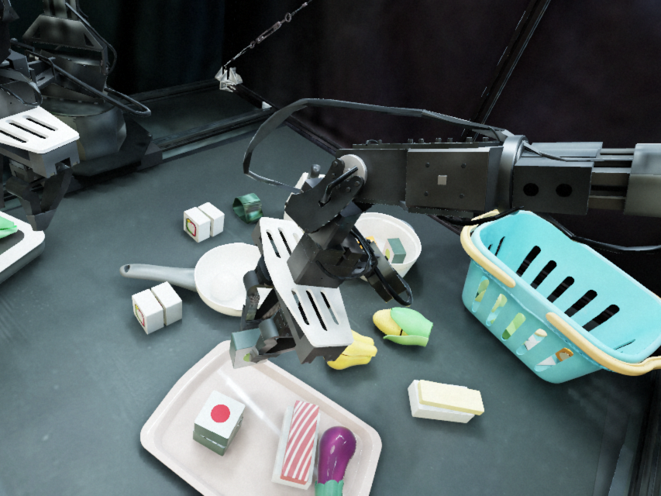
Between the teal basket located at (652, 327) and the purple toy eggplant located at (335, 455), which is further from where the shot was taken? The teal basket, I'd say.
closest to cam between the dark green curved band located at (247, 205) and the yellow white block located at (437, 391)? The yellow white block is closer.
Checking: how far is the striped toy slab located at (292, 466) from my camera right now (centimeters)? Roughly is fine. I'd say 39 cm.
